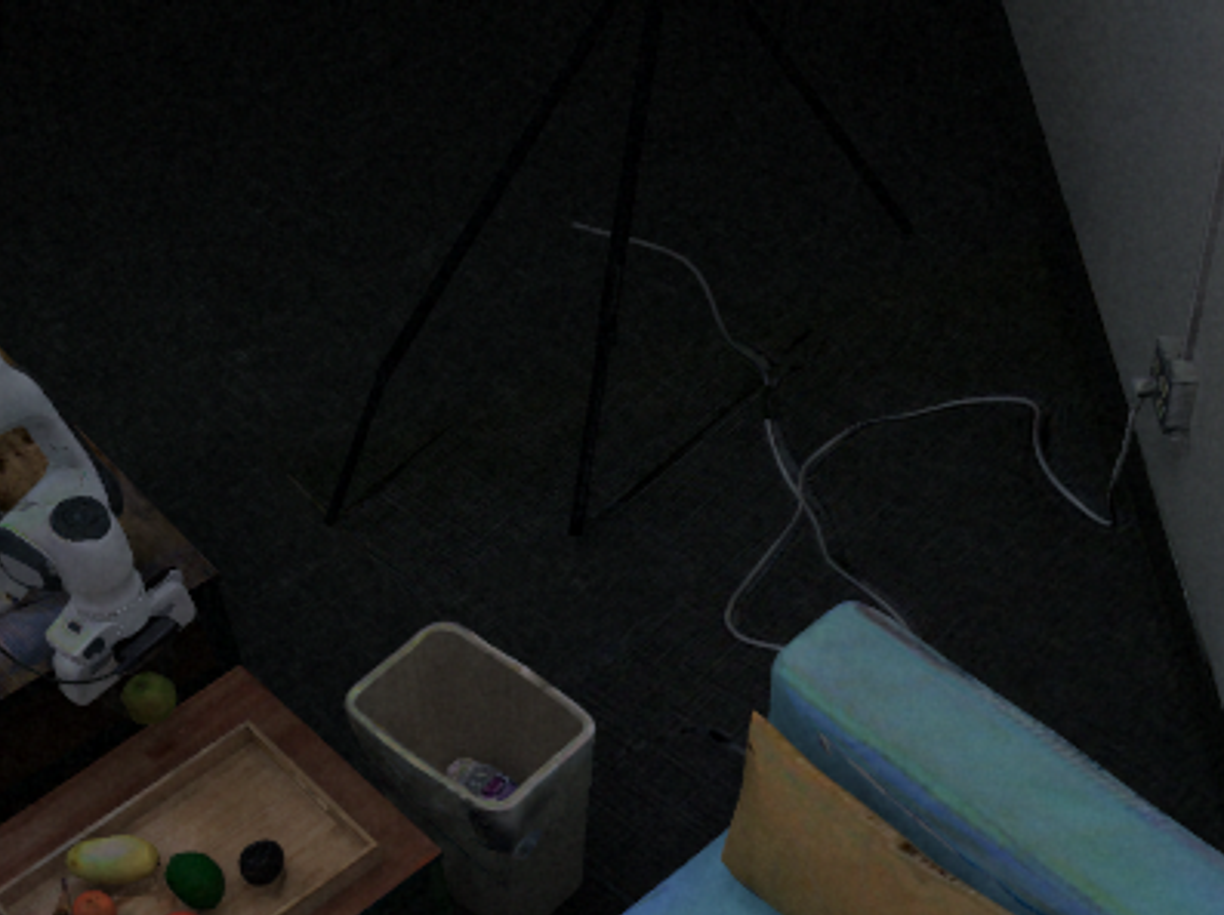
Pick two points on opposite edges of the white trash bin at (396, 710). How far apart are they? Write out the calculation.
Actual span ≈ 44.0 cm
Opposite edges: (379, 665), (582, 868)
Apparent span = √((582 − 379)² + (868 − 665)²) = 287 px
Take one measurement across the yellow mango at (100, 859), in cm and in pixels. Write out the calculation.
Actual span ≈ 11.7 cm
Opposite edges: (67, 859), (159, 859)
Apparent span = 159 − 67 = 92 px
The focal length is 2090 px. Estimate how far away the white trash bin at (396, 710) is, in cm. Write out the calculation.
Distance from the camera = focal length × actual span ÷ apparent span = 2090 × 44.0 ÷ 287 = 320.4 cm
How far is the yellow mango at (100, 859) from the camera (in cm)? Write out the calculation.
Distance from the camera = focal length × actual span ÷ apparent span = 2090 × 11.7 ÷ 92 = 265.8 cm
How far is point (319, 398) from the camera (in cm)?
397.0
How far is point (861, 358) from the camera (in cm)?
394.0
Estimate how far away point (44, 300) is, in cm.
420.9
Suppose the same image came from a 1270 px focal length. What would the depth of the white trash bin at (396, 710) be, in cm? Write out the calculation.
Distance from the camera = focal length × actual span ÷ apparent span = 1270 × 44.0 ÷ 287 = 194.7 cm
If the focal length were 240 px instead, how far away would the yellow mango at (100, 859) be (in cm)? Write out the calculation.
Distance from the camera = focal length × actual span ÷ apparent span = 240 × 11.7 ÷ 92 = 30.5 cm
